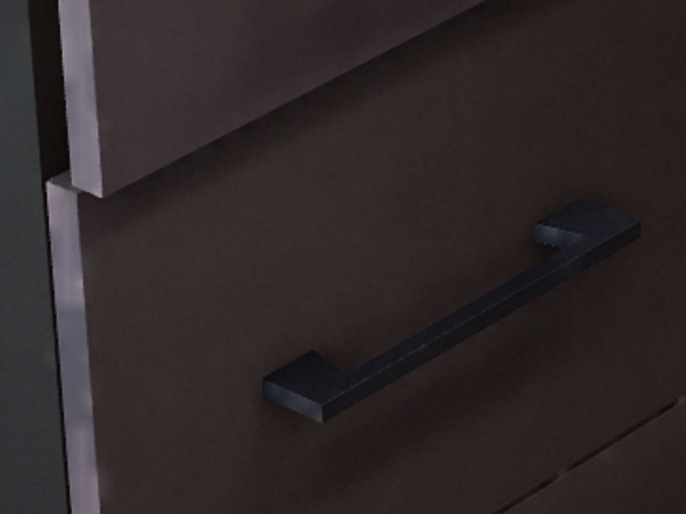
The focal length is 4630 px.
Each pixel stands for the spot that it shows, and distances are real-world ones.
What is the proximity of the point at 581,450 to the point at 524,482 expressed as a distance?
42 millimetres

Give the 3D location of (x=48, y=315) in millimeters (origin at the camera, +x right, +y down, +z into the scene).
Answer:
(-127, 25, 1985)

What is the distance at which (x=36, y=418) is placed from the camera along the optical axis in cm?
202.0

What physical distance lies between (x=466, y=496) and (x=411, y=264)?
145 mm

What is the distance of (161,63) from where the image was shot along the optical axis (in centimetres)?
192.9

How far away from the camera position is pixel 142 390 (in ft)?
6.60

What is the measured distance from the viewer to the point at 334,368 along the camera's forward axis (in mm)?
2076

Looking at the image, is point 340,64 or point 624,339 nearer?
point 340,64

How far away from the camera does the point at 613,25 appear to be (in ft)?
7.17

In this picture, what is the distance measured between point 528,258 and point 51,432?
28.9 centimetres

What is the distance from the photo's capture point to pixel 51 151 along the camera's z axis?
1950 mm

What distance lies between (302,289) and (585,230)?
17.2cm

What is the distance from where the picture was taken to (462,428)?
2196 mm

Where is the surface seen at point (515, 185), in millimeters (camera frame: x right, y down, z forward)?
(81, -34, 2167)

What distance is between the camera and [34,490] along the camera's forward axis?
6.700ft

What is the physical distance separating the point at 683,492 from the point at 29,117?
1.788 feet

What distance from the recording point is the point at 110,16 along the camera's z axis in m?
1.90

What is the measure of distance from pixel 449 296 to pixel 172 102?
0.26 metres

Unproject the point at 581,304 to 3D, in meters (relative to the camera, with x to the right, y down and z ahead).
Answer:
(0.115, 0.023, 2.237)
